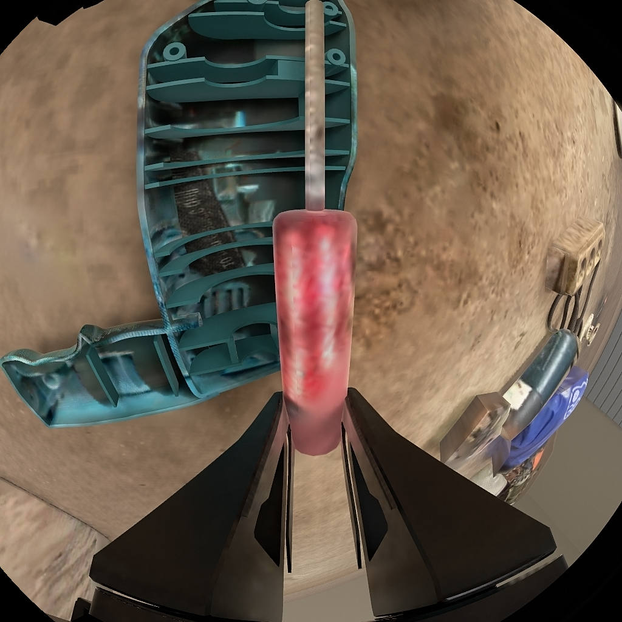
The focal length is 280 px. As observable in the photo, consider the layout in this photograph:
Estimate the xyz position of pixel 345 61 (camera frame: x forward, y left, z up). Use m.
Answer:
(0.072, -0.013, 0.091)

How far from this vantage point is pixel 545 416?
31.9 centimetres

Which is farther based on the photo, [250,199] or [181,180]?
[250,199]

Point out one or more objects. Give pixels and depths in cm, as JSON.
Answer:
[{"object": "beige power strip", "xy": [585, 242], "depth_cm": 20.1}, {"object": "red screwdriver", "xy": [325, 259], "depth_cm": 6.3}]

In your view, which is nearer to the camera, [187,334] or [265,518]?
[265,518]

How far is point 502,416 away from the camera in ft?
0.859

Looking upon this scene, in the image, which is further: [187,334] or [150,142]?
[187,334]

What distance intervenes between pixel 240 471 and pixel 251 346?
2.97 inches

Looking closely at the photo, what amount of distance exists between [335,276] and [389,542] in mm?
60

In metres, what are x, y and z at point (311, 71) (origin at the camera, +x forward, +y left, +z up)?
(0.050, 0.000, 0.059)

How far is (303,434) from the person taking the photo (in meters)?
0.088

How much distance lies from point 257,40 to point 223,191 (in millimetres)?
68

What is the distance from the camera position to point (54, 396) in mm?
93

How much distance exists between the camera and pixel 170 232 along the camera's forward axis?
0.092 m

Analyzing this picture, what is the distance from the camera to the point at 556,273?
0.228m

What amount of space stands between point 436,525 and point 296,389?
2.20 inches

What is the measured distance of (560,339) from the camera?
0.968ft

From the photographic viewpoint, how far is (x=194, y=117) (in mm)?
82
